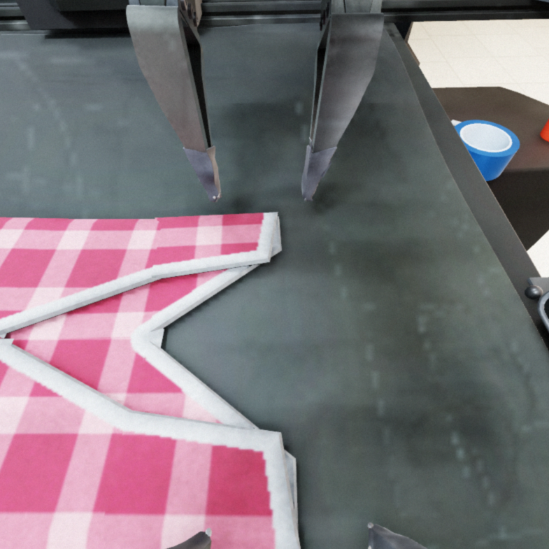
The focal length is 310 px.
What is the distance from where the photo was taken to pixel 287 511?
0.351 feet

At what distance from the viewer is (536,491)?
0.117 metres

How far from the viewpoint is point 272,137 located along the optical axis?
257 mm

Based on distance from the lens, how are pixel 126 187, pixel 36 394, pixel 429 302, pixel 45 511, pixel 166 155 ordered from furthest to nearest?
pixel 166 155 > pixel 126 187 > pixel 429 302 > pixel 36 394 > pixel 45 511

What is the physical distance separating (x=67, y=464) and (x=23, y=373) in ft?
0.156

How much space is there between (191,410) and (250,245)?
9.1 cm

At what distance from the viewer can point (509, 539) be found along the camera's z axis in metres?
0.109

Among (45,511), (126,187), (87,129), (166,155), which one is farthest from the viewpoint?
(87,129)

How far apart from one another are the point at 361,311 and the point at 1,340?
0.175m

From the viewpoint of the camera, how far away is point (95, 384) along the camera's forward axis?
0.453 ft

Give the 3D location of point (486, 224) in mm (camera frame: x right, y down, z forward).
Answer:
(134, -31, 201)

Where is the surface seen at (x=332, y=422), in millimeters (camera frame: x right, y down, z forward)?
(25, 64, 133)

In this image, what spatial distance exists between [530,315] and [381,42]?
1.108 feet

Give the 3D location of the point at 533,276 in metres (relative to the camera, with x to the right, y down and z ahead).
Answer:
(0.146, 0.002, 0.177)

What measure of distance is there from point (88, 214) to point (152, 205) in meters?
0.041

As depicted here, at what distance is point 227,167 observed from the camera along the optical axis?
0.235 metres

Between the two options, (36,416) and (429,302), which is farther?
(429,302)

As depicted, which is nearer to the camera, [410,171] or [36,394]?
[36,394]

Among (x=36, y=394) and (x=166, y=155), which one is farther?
(x=166, y=155)

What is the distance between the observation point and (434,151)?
0.245 m

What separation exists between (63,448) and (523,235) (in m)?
0.858

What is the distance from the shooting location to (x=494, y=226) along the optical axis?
0.200m

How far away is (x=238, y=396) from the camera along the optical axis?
139mm
